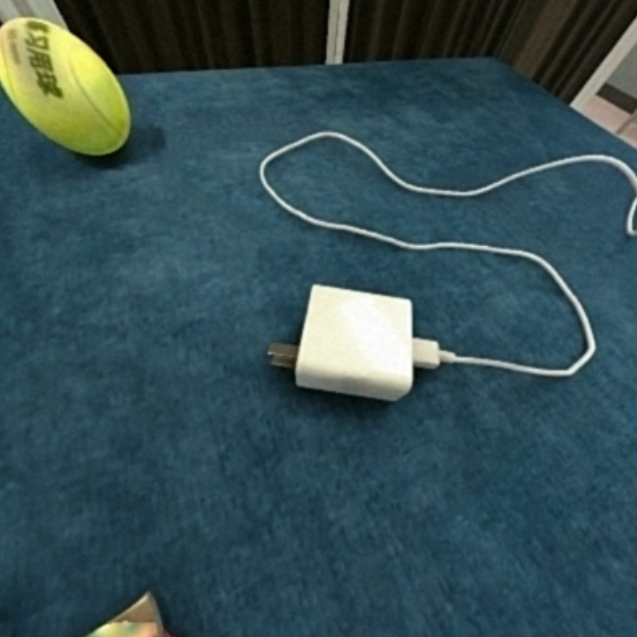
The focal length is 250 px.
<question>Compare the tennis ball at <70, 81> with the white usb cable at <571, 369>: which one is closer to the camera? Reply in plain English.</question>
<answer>When the tennis ball at <70, 81> and the white usb cable at <571, 369> are compared by distance to the camera, the closer is the white usb cable.</answer>
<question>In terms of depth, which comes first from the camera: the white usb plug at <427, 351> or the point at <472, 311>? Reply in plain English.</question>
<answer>For the white usb plug at <427, 351> versus the point at <472, 311>, closer to the camera is the white usb plug at <427, 351>.</answer>
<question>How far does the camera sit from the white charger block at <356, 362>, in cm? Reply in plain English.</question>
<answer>The camera is separated from the white charger block at <356, 362> by 10.4 cm.</answer>
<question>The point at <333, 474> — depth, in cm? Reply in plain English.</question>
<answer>Along the camera's viewing axis, the point at <333, 474> is 10.3 cm out.</answer>
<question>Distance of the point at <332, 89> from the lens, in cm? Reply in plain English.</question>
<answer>The z-distance from the camera to the point at <332, 89> is 31.9 cm.</answer>
